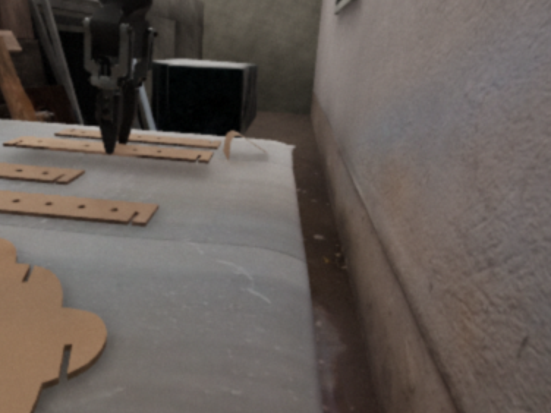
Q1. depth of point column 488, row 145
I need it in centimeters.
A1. 60.7 cm

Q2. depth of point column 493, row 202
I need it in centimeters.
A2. 58.7 cm

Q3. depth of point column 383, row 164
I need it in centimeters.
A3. 122.1 cm

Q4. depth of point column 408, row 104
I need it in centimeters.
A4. 101.3 cm

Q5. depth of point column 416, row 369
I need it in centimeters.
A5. 83.5 cm

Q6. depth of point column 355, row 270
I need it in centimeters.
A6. 151.8 cm

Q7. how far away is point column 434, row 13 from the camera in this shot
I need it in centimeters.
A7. 86.9 cm

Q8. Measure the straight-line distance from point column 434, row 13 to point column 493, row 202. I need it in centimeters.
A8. 49.1 cm

